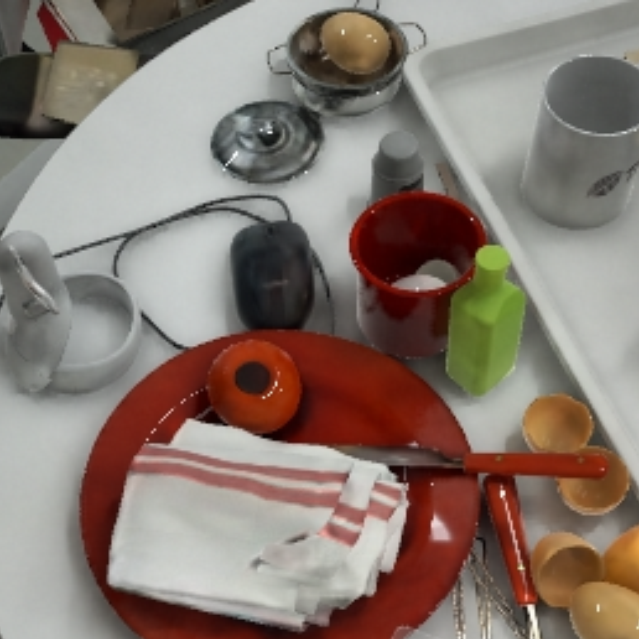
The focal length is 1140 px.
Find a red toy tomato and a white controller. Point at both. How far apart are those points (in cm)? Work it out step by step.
Red toy tomato: at (261, 370), depth ≈ 75.1 cm
White controller: at (33, 350), depth ≈ 78.9 cm
Offset across the image ≈ 15.9 cm
Depth offset = 78.9 − 75.1 = 3.8 cm
Straight-line distance = √(offset across the image² + depth offset²) = √(15.9² + 3.8²) = 16.3 cm
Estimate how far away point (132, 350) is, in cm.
80.9
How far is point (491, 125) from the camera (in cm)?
92.0
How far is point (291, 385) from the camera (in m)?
0.755
